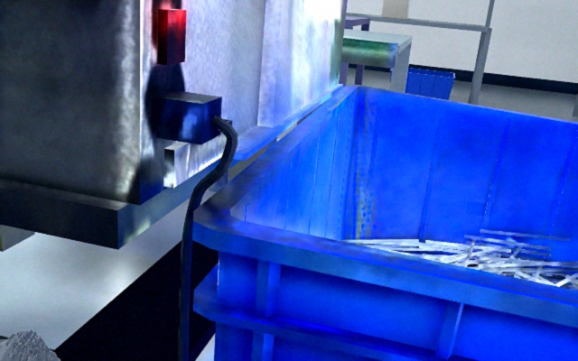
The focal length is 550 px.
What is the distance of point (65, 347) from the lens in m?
0.422

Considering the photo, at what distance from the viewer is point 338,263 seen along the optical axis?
0.257m

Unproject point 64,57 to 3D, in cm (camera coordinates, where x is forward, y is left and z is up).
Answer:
(27.5, 11.2, 6.1)

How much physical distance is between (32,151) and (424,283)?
21.4 cm

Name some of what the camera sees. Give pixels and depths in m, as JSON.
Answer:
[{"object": "power cord", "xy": [183, 278], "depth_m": 0.330}, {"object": "power plug", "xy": [183, 116], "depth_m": 0.280}]

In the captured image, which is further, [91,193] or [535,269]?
[535,269]

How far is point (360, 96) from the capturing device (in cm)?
75.1

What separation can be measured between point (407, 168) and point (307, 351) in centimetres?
51.1

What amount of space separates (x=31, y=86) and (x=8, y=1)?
0.138ft

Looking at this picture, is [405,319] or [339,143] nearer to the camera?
[405,319]

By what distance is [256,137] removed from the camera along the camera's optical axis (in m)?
0.424

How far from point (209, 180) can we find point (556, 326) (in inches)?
7.40

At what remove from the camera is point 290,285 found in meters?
0.281

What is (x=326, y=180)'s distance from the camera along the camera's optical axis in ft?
2.011

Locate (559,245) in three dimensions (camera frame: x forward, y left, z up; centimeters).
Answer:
(74.7, -36.6, -8.7)

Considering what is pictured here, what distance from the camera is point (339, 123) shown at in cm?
63.2

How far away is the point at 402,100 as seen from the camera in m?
0.743

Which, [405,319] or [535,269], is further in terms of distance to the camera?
[535,269]
